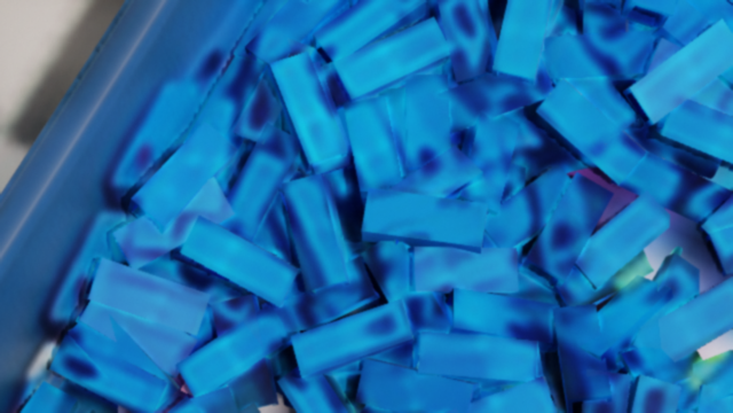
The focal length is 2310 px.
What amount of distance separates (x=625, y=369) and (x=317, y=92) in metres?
0.08

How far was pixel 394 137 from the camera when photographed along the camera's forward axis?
474 millimetres

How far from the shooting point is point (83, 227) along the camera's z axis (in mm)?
465

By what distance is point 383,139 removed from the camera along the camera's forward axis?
1.550 ft

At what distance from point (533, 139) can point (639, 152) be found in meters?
0.02

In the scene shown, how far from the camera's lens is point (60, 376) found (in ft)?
1.55

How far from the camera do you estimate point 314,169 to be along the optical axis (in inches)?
18.58

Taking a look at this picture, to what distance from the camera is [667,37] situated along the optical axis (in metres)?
0.47

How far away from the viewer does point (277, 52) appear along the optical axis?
0.48m

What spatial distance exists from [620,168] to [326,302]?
2.61 inches

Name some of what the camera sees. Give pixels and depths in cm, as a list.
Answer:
- blue connector shell (407, 215): 45.8 cm

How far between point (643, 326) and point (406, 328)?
1.87 inches

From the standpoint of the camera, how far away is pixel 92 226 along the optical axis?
1.534 feet

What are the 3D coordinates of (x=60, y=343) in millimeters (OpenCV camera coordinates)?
(-63, 28, 473)

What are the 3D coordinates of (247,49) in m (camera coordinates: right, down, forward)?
(-0.025, -0.033, 0.481)
